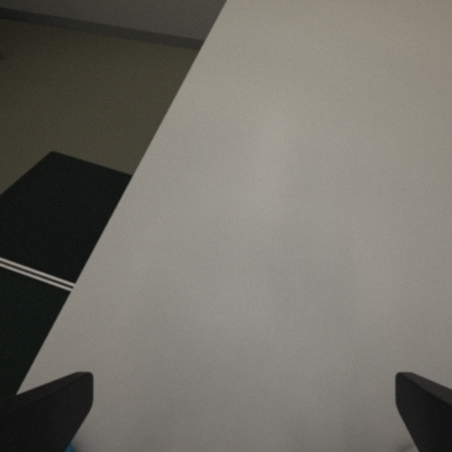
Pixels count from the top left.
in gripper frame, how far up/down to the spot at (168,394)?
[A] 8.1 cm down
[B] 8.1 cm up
[A] 8.1 cm down
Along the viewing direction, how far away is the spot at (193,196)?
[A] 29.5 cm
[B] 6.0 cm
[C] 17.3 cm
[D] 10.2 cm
[A] 29.5 cm
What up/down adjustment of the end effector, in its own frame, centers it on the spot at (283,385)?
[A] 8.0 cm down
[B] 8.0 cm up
[A] 8.0 cm down
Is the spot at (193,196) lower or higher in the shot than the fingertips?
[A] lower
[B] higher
[B] higher
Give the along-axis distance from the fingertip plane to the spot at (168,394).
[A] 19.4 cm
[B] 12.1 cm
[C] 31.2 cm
[B] 12.1 cm
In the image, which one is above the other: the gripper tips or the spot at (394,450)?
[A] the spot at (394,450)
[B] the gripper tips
[B] the gripper tips
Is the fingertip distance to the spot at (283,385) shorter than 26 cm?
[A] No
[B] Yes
[B] Yes
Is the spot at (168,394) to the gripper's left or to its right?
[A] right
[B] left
[B] left
